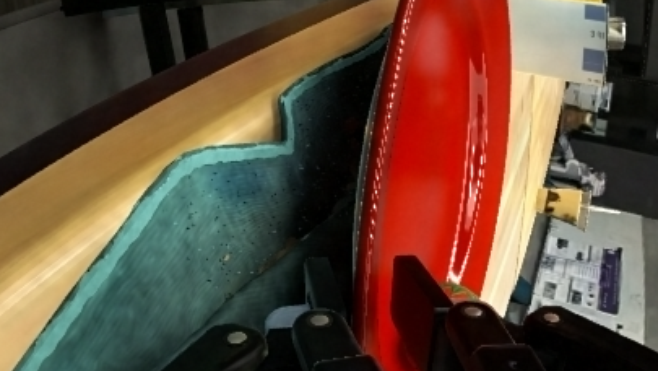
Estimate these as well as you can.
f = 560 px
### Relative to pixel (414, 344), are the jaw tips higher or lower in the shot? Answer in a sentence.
In the shot, the jaw tips appear higher than pixel (414, 344).

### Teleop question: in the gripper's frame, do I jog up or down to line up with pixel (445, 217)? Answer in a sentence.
In gripper coordinates, pointing straight at pixel (445, 217) requires the gripper to move down.

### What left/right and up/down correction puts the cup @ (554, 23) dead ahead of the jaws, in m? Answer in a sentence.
Depth aside, aligning with the cup @ (554, 23) needs a move of 0.205 metres to the right and 0.100 metres up.

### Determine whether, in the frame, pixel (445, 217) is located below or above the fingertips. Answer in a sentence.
Pixel (445, 217) appears above the fingertips in the frame.

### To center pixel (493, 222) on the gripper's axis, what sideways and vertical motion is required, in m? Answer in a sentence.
The in-plane displacement from the gripper axis to pixel (493, 222) amounts to 0.129 metres to the right and 0.040 metres down.

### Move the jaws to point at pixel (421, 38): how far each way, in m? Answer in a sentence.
To line the gripper up with pixel (421, 38), it should move 0.039 metres to the right and 0.074 metres up.

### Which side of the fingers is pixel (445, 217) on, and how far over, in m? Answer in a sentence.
The lateral offset of pixel (445, 217) from the gripper fingertips is 0.077 metres to the right.

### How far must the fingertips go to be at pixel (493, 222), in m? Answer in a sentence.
Measured at the fingertips, my distance to pixel (493, 222) is 0.222 metres.

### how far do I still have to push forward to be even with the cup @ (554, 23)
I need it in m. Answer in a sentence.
To be level with the cup @ (554, 23), the gripper must still advance 0.250 metres.

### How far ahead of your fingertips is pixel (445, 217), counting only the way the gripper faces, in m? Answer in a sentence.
Along where the gripper points, the separation between its tips and pixel (445, 217) is 0.131 metres.

